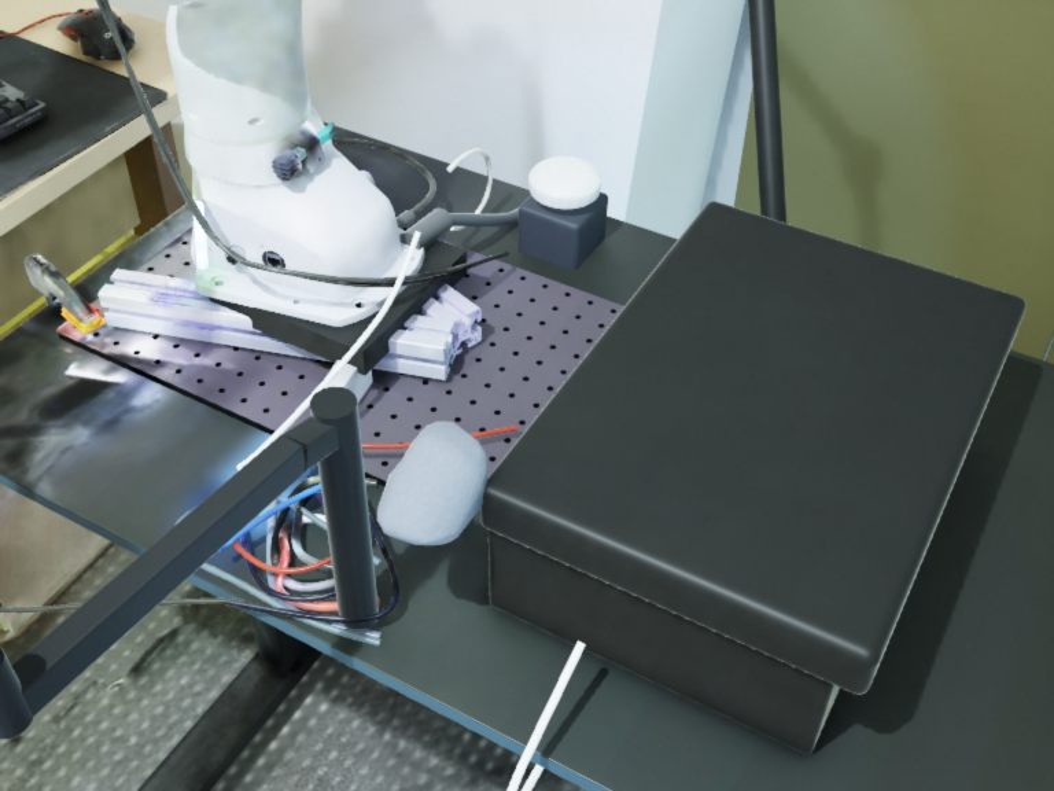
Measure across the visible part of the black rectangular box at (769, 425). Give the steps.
Real span ~ 28.3 cm
Edges: (588, 350), (947, 499)
Span in pixels = sqrt((947 - 588)**2 + (499 - 350)**2) = 389 px
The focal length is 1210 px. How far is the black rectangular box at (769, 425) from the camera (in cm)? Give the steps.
Depth = focal length * real span / span in pixels = 1210 * 28.3 / 389 = 88.0 cm
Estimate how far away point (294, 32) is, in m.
0.986
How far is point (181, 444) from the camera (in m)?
1.050
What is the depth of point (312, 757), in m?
1.657
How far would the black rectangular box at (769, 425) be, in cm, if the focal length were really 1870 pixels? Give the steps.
Depth = focal length * real span / span in pixels = 1870 * 28.3 / 389 = 136.0 cm
